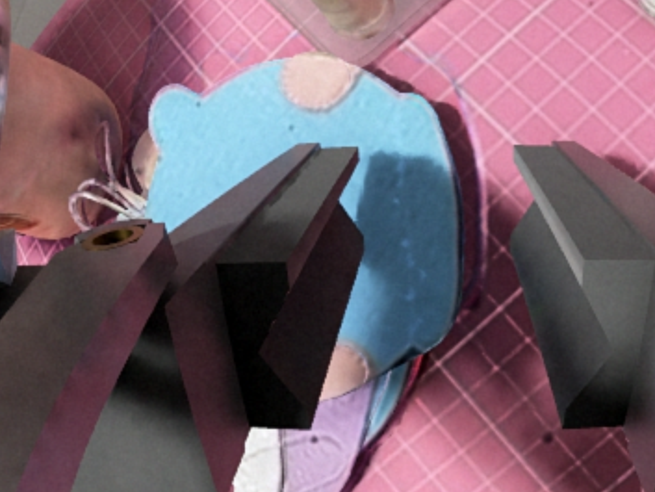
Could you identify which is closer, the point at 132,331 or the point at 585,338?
the point at 132,331

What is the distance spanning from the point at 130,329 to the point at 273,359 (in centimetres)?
2.6

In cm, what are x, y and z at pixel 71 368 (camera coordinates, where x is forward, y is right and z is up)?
(2.9, -1.4, -0.6)

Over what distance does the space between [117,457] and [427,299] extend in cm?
8.4

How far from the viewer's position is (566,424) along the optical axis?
0.189 feet

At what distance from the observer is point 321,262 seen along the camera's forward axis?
8.8cm

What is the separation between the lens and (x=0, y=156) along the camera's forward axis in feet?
0.457

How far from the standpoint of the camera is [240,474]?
13.8cm

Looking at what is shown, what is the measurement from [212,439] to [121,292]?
2.3cm

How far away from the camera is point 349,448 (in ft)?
0.429

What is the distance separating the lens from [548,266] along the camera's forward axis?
0.082 metres

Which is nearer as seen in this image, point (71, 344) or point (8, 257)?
point (71, 344)

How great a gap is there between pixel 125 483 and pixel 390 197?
9.0cm

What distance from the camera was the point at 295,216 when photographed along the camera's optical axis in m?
0.069

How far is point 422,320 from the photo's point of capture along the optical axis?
0.124 meters

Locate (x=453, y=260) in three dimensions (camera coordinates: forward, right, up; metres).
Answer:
(0.124, 0.028, -0.003)

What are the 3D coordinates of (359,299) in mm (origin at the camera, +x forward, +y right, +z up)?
(128, 7, -12)

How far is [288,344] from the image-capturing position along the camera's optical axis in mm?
67

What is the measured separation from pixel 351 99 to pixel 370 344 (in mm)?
57
